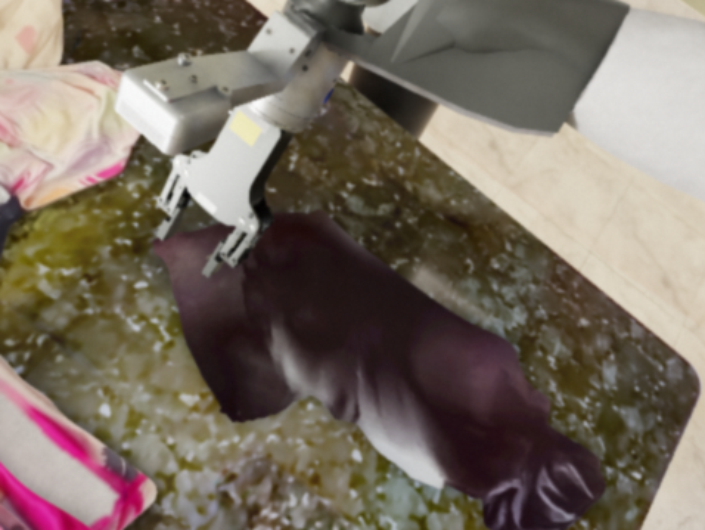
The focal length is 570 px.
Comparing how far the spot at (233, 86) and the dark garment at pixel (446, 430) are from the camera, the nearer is the spot at (233, 86).
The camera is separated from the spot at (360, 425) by 51 centimetres.
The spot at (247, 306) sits 51 centimetres from the camera.
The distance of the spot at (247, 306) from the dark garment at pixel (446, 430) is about 21 centimetres.
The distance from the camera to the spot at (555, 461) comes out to 52 centimetres.
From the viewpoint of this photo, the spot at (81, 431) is 43 centimetres away.
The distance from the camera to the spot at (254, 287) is 52 centimetres.
